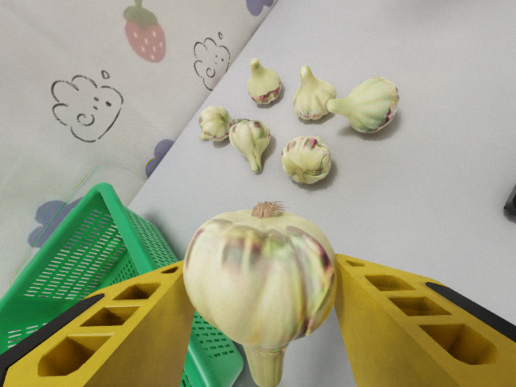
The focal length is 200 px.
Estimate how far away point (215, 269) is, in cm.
6.4
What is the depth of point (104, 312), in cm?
5.9
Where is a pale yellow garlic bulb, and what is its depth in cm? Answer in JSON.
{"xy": [259, 259], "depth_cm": 6.2}
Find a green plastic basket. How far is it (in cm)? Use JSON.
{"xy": [28, 312], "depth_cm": 32.0}
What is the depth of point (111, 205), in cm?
26.7
